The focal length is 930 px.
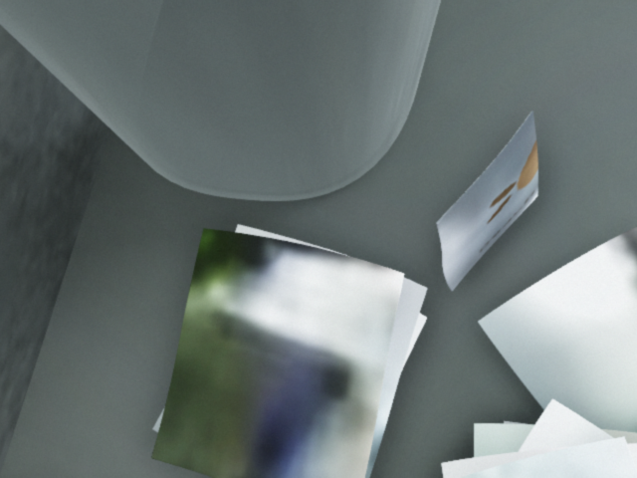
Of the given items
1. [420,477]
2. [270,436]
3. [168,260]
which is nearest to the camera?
[270,436]

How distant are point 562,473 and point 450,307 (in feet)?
0.168

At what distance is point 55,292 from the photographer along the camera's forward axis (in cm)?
25.5

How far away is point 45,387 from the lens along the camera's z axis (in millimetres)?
251

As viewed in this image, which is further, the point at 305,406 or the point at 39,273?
the point at 39,273

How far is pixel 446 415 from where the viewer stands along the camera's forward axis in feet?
0.775

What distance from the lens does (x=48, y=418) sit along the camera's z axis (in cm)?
24.9

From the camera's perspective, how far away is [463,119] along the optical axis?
253 mm

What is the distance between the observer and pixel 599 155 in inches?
9.70

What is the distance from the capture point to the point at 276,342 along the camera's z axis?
212 millimetres

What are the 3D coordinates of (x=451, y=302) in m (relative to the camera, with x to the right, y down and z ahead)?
(0.035, 0.016, 0.243)

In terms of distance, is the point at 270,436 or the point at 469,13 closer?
the point at 270,436

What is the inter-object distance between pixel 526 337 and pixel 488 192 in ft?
0.148

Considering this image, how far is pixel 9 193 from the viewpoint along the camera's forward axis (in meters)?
0.219

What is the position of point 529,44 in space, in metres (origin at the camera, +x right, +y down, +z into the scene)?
(0.058, -0.053, 0.256)

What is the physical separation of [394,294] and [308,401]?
1.24 inches

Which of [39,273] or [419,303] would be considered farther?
[39,273]

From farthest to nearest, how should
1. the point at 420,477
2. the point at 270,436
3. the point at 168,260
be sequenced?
the point at 168,260 > the point at 420,477 > the point at 270,436

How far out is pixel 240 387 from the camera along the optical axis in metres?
0.211

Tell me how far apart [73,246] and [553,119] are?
0.136 m

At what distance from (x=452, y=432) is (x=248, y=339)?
0.061 m

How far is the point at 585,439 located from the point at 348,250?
3.00 inches

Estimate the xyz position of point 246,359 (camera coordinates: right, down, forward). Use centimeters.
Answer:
(-1.6, 2.8, 21.2)
